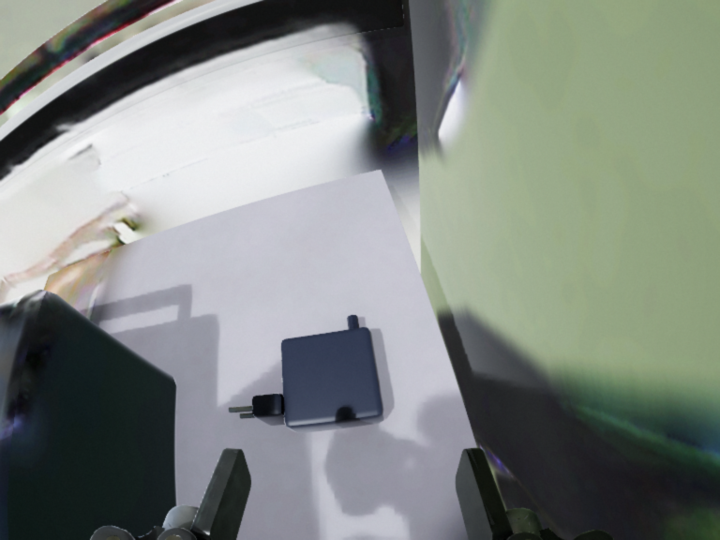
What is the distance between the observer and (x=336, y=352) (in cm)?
22.4

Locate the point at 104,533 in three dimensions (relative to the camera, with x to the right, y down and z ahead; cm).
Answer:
(-7.1, 7.3, 5.8)

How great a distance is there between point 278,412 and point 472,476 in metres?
0.140

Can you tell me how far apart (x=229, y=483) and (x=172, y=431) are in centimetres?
16.8

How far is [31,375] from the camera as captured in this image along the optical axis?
0.111m

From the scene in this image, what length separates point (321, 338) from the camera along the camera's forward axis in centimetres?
23.1

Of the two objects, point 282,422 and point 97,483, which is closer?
point 97,483

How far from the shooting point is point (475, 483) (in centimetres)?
9.0

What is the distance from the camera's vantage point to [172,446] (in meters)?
0.209

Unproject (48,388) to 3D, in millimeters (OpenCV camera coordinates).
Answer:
(-156, 59, 118)

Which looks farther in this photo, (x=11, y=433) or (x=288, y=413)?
(x=288, y=413)

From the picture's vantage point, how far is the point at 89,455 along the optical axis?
5.15 inches

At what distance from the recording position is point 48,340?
127 mm

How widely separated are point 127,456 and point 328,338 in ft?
0.512

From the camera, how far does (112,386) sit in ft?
0.553

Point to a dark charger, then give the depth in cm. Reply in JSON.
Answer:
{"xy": [335, 365], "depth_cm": 21.9}

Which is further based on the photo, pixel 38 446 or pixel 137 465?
pixel 137 465

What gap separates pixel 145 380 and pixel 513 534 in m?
0.235
